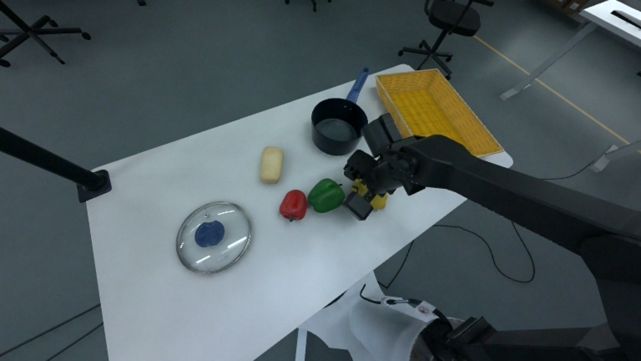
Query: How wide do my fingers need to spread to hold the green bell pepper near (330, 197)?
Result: Close to 95 mm.
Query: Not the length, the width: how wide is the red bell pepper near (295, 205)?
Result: I'd say 65 mm.
